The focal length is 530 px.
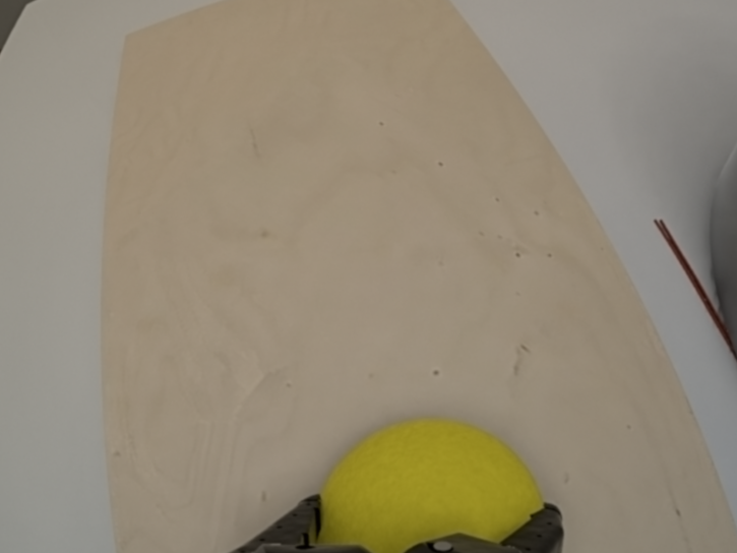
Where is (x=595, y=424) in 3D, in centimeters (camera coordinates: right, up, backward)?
(8.9, -5.7, -18.8)

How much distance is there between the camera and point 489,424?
0.194 metres

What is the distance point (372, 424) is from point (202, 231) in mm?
130

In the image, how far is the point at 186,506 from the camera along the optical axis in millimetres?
189

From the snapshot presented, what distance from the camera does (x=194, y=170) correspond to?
0.280 metres

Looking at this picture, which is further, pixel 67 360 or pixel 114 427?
pixel 67 360

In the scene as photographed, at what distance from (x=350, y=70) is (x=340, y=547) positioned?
27.4 cm

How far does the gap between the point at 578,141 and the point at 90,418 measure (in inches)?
11.58

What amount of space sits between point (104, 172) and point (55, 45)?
9.18 inches

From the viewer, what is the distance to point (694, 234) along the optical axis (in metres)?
0.238

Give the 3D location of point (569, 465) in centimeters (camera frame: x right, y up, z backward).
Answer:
(7.6, -7.1, -18.2)

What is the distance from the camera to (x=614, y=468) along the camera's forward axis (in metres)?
0.178

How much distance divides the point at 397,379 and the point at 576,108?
0.651ft

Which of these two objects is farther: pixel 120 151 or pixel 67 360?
pixel 120 151

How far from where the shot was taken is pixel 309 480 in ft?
0.625

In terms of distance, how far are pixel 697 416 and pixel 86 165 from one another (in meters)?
0.377

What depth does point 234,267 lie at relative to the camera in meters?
0.243

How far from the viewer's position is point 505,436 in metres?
0.191

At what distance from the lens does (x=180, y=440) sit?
0.203 m

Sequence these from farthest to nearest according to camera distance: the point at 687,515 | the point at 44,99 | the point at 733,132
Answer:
1. the point at 44,99
2. the point at 733,132
3. the point at 687,515

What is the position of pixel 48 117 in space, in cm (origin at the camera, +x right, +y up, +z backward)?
(-25.2, 12.9, -35.4)

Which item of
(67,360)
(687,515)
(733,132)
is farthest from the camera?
(733,132)

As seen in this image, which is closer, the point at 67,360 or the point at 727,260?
the point at 727,260
